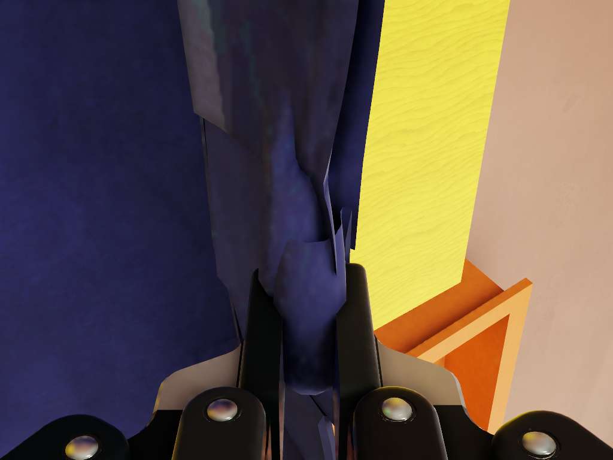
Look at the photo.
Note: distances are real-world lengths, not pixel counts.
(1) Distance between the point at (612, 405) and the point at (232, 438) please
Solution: 1267 millimeters.
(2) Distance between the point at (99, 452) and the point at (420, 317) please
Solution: 509 millimeters.
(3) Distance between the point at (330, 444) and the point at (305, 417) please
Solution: 12 millimeters.
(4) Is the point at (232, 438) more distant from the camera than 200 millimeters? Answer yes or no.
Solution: No.
